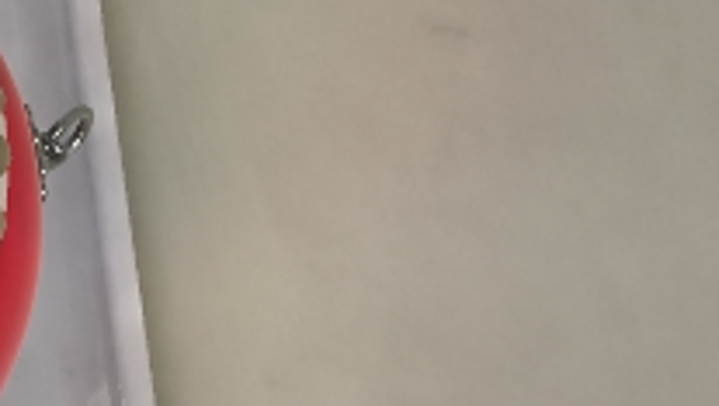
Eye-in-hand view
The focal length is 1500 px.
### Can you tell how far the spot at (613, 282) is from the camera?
40.4 cm

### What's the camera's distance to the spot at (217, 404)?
37.0 cm

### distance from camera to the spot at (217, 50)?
39.6 cm

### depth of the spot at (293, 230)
38.7 cm

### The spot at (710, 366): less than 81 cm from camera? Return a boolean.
True

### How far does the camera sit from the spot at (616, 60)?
42.4 cm

